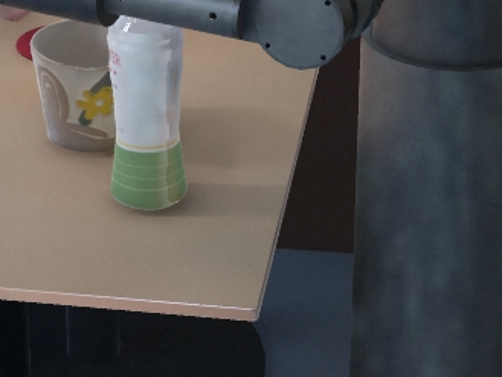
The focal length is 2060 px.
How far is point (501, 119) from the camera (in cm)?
171.6
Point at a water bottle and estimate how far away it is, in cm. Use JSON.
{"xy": [139, 168], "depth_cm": 171.3}
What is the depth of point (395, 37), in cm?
171.6
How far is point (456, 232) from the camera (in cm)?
175.5
